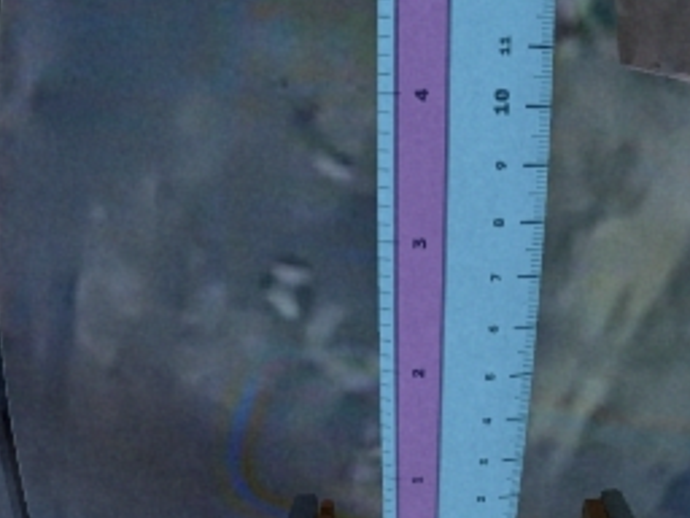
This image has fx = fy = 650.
Prompt: Find the real distance, not the image one, between the spot at (x=443, y=279) and the spot at (x=405, y=214).
Response: Estimated: 14 mm.

Prompt: is the spot at (x=489, y=236) closer than 200 mm to the camera
Return a boolean.
Response: True

Prompt: Range to the spot at (x=475, y=174)?
Response: Close to 106 mm.

Prompt: dist the spot at (x=448, y=352) to the spot at (x=454, y=217)?
Response: The distance is about 26 mm.

Prompt: Where along the depth axis is the spot at (x=448, y=511), counting from the camera?
Response: Estimated at 130 mm.

Prompt: The spot at (x=454, y=217): less than 45 mm from camera? Return a boolean.
Response: False

